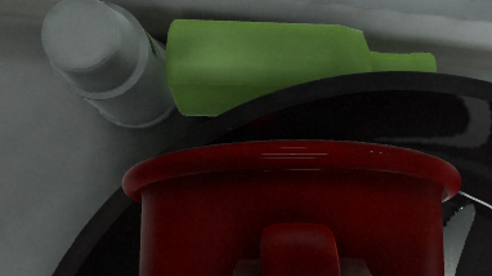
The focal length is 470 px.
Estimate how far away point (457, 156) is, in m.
0.227
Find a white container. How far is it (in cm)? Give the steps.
Location: (108, 67)
Opposite edges: (78, 95), (142, 28)
Size in the image = sqrt((142 - 78)^2 + (95 - 28)^2) = 93 px
Real size: about 3.6 cm
Depth = focal length * real size / size in the image = 470 * 3.6 / 93 = 18.2 cm
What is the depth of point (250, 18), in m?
0.214
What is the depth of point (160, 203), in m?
0.107
